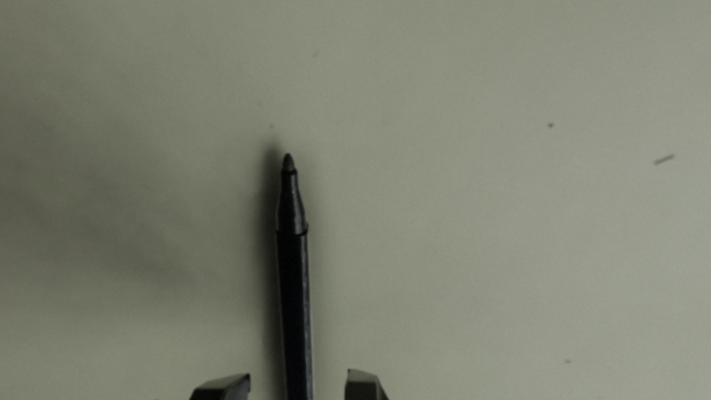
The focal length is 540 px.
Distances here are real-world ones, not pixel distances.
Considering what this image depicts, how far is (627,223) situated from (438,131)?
0.067 meters

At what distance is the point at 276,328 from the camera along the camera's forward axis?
183 mm

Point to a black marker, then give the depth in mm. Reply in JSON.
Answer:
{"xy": [295, 374], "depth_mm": 179}

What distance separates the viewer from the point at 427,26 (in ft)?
0.456

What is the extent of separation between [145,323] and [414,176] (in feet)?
0.337

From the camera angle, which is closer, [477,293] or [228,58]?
[228,58]

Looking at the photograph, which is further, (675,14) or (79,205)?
(79,205)

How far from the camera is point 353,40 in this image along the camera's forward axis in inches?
5.52

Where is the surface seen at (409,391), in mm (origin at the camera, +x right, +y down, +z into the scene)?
(20, 70, 198)

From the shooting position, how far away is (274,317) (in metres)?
0.181

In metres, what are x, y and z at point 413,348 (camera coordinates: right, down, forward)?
(0.020, 0.051, 0.188)

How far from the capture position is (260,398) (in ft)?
0.650

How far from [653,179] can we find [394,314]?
8.9 cm

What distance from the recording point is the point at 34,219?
16.3 centimetres

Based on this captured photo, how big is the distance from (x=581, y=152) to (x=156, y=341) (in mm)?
149

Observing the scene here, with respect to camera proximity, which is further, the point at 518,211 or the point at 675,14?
the point at 518,211

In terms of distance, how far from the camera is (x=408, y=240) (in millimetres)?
168

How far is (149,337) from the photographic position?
184 millimetres
